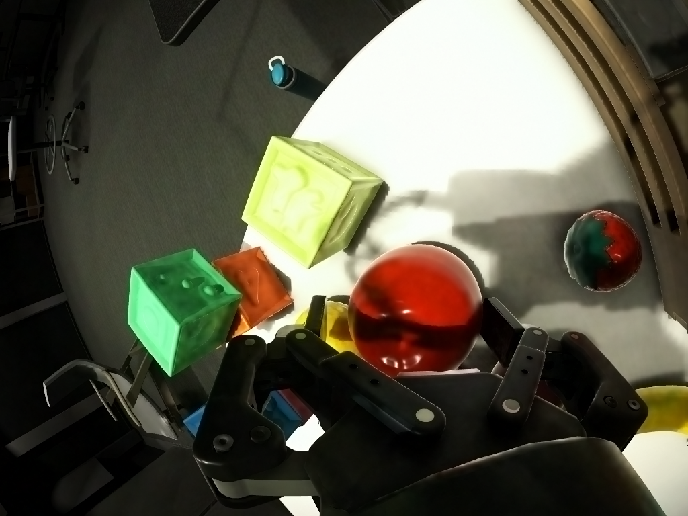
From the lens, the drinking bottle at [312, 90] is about 84.0 centimeters away.
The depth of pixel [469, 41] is 14.1 centimeters.
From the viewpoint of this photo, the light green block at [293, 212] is 16.0 centimeters away.
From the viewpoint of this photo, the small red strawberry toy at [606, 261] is 10.7 centimeters away.
